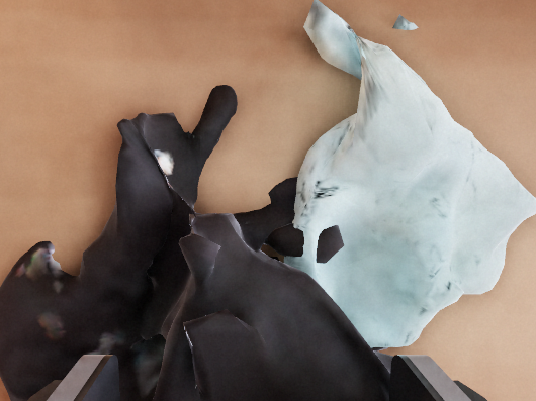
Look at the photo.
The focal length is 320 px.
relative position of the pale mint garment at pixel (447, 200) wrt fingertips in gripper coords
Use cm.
6.2 right, 4.2 up, 2.9 forward
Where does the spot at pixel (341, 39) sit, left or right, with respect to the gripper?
right
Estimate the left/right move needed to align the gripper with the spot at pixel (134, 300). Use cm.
4.1 left
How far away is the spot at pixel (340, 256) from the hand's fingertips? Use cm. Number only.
5.2
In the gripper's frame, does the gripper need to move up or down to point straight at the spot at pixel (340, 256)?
up
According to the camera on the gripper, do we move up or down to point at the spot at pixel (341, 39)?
up
